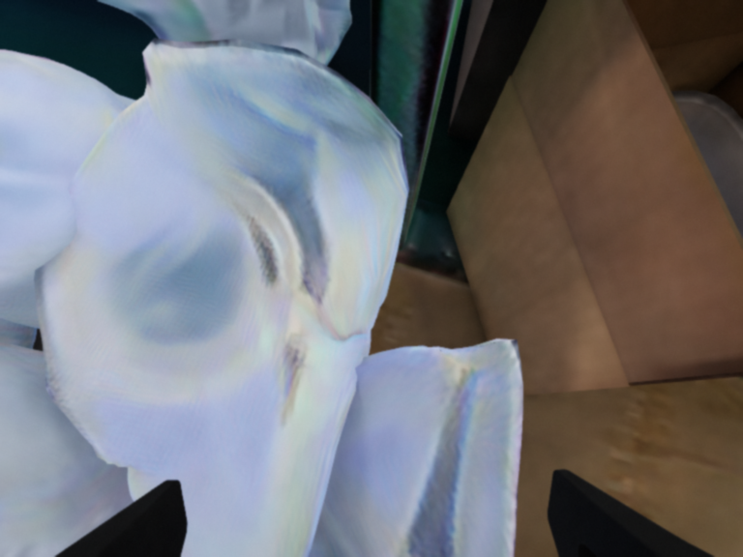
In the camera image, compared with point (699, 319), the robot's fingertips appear lower.
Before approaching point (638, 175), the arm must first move 107 mm to the right and 59 mm up.
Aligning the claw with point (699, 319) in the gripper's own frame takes 121 mm to the right and 12 mm up.
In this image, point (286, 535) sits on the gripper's left.
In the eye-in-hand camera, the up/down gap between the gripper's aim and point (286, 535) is 65 mm down.
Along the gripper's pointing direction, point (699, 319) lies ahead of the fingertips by 68 mm.
